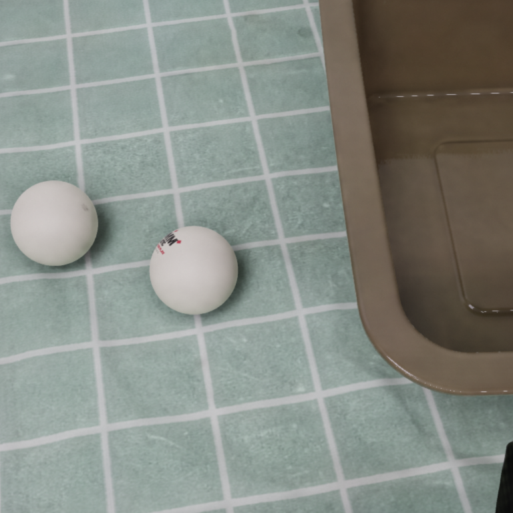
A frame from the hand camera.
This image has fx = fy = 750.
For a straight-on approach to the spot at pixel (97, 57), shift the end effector 3.1 inches left and 1.9 inches up.
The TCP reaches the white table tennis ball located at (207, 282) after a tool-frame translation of 0.5 inches left, 1.5 inches down and 8.0 inches forward.
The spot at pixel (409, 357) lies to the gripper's right.
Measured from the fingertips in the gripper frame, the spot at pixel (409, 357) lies 2.2 inches right, 1.4 inches down and 4.8 inches forward.
